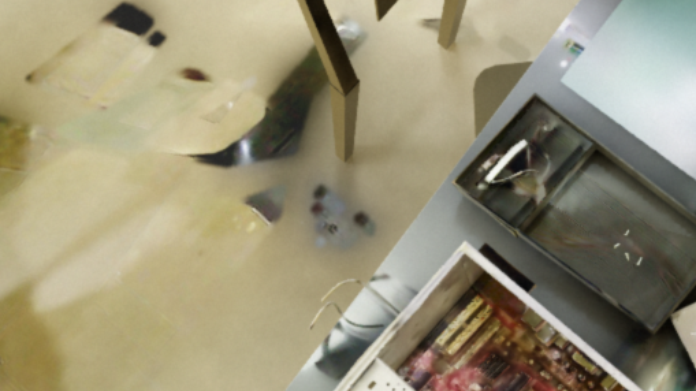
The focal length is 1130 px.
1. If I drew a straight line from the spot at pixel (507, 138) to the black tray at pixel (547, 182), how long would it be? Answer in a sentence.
The black tray at pixel (547, 182) lies at a distance from the spot at pixel (507, 138) of about 0.09 m.
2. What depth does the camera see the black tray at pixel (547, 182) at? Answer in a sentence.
In camera coordinates, the black tray at pixel (547, 182) has a depth of 1.52 m.
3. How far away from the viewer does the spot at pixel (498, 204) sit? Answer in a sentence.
Judging by eye, the spot at pixel (498, 204) is 1.53 m from the camera.
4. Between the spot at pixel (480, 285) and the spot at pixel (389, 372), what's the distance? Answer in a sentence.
The vector from the spot at pixel (480, 285) to the spot at pixel (389, 372) has a length of 0.22 m.
